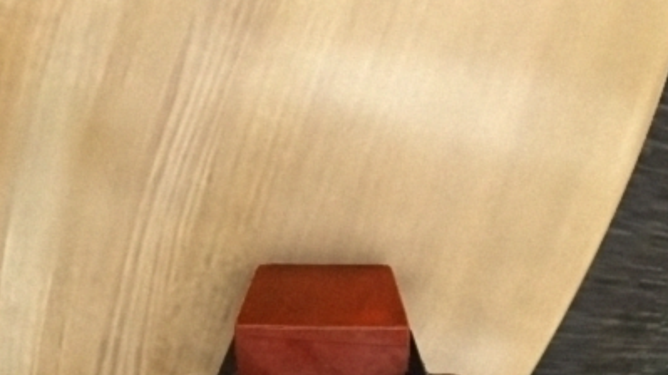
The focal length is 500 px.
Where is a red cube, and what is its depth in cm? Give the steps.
Position in the image: (349, 364)
Edge pixels: (236, 361), (408, 361)
Apparent size = 408 − 236 = 172 px
Physical size ≈ 4.9 cm
Distance from the camera = focal length × physical size / apparent size = 500 × 4.9 / 172 = 14.2 cm
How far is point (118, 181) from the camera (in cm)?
18.0
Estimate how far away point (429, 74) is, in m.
0.173
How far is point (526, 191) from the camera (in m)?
0.181
